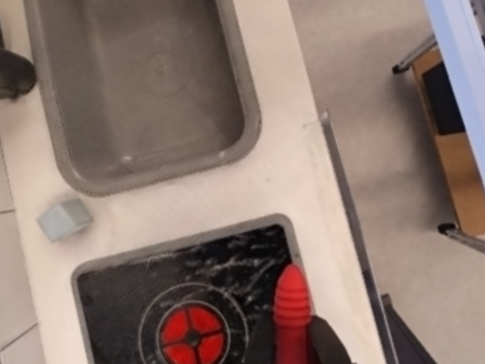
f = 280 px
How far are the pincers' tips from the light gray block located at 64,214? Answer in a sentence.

Distance from the claw tips to the light gray block located at 64,214 is estimated at 19.2 centimetres.

